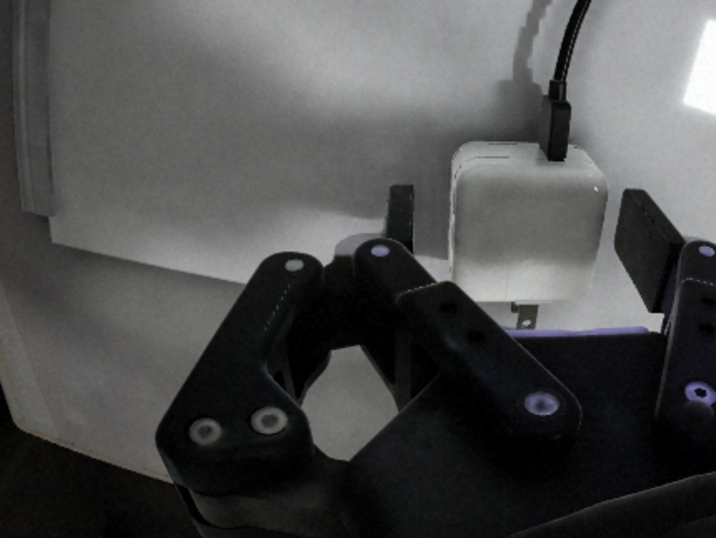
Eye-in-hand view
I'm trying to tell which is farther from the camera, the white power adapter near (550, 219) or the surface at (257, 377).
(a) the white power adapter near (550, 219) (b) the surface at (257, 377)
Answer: (a) the white power adapter near (550, 219)
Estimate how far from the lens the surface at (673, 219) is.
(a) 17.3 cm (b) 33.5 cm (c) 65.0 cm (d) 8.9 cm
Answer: (a) 17.3 cm
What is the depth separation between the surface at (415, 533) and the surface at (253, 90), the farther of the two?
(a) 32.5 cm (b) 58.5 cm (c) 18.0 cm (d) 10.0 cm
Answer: (d) 10.0 cm
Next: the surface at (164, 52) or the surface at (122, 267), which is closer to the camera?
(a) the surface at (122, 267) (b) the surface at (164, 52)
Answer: (b) the surface at (164, 52)
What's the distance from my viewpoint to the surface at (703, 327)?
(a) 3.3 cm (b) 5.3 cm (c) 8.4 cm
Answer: (c) 8.4 cm
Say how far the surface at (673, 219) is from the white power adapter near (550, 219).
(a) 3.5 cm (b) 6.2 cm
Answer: (b) 6.2 cm
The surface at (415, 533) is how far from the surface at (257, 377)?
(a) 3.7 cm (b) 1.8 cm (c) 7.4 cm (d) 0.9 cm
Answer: (a) 3.7 cm
